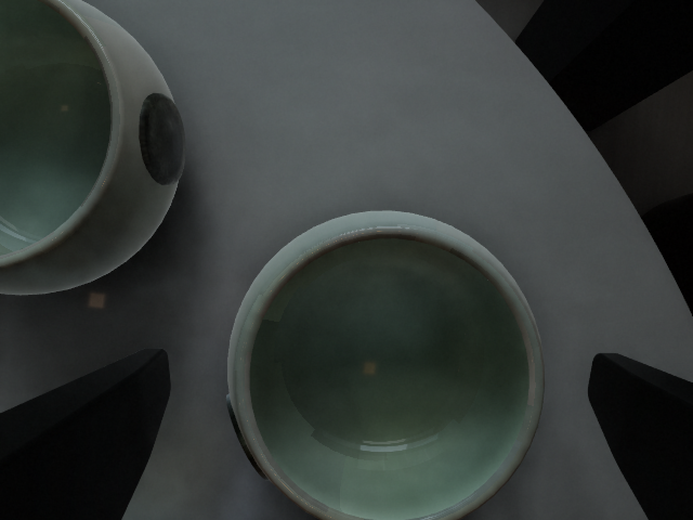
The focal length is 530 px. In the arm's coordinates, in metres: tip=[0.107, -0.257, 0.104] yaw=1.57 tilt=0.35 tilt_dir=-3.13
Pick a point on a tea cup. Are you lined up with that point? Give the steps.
Tea cup: at (380, 350)
Where the gripper would land: (373, 356)
Gap right in the image ~ 0.002 m
Gap up in the image ~ 0.002 m
Image right, in the arm's axes = (cos(yaw), sin(yaw)) = (cos(1.57), sin(1.57)) = (0.001, 1.000)
Image up, in the arm's axes = (-sin(yaw), cos(yaw)) = (-1.000, 0.001)
Move = gap right * image right + gap up * image up = 0.002 * (0.001, 1.000) + 0.002 * (-1.000, 0.001) = (-0.002, 0.002) m
Goal = tip + move = (0.107, -0.257) + (-0.002, 0.002) = (0.105, -0.255) m
Length of the move = sqrt((-0.002)**2 + 0.002**2) = 0.003 m
Lined up (within 0.02 m)? 0.003 < 0.02, so yes
